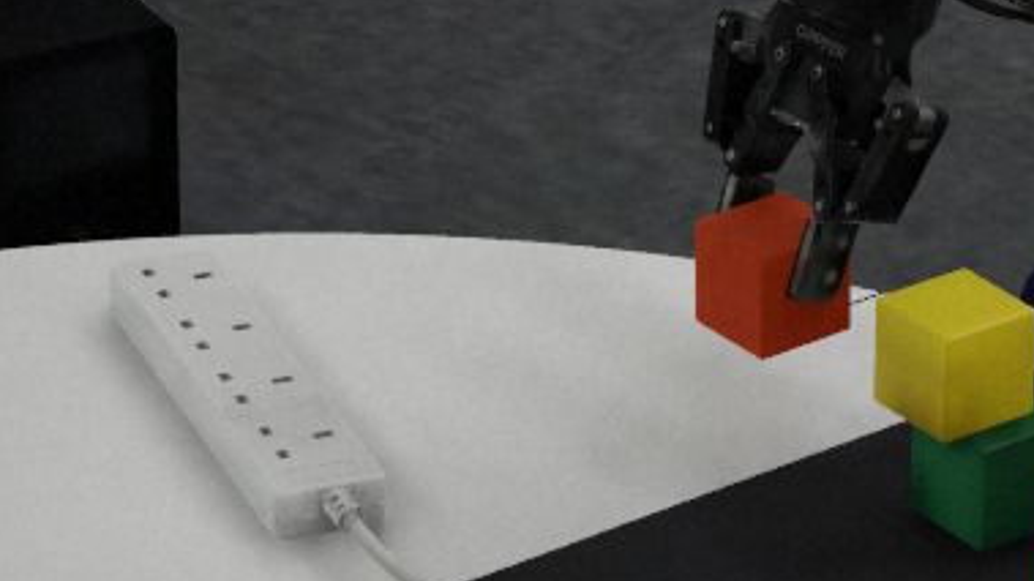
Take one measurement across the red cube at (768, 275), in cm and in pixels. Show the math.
Real size ~ 6.8 cm
Edges: (745, 205), (793, 348)
Size in pixels = sqrt((793 - 745)**2 + (348 - 205)**2) = 151 px
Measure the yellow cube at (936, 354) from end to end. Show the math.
Real size ~ 6.7 cm
Edges: (875, 354), (1033, 354)
Size in pixels = 1033 - 875 = 158 px
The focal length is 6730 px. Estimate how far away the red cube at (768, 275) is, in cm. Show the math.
Depth = focal length * real size / size in pixels = 6730 * 6.8 / 151 = 303.1 cm
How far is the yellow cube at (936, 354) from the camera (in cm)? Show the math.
Depth = focal length * real size / size in pixels = 6730 * 6.7 / 158 = 285.4 cm
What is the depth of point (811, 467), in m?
2.922
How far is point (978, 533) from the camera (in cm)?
285.1
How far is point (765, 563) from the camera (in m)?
2.846
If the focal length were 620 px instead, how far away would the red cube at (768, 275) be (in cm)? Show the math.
Depth = focal length * real size / size in pixels = 620 * 6.8 / 151 = 27.9 cm
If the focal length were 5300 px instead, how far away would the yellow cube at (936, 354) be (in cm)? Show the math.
Depth = focal length * real size / size in pixels = 5300 * 6.7 / 158 = 224.7 cm
